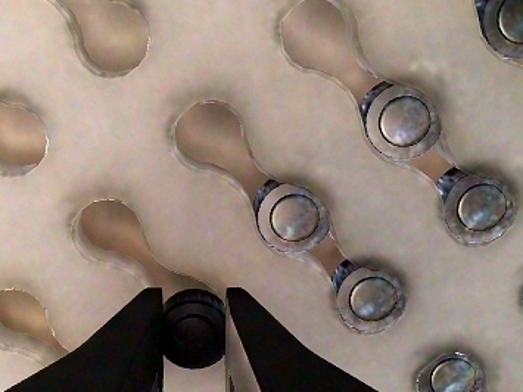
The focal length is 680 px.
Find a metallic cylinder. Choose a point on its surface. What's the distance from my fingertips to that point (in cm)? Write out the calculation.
Where the fingertips would meet: pixel (194, 320), depth: about 11.4 cm
Metallic cylinder: pixel (486, 214), depth: about 10.7 cm
Ahead = object depth - fingertip depth = 10.7 - 11.4 = -0.7 cm
Right of the fingertips: about 4.6 cm
Down from the fingertips: about -1.8 cm
Total distance = sqrt(ahead^2 + right^2 + down^2) = sqrt((-0.7)^2 + 4.6^2 + (-1.8)^2) = 5.0 cm
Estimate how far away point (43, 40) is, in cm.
10.1
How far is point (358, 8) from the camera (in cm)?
10.0
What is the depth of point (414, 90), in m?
0.10
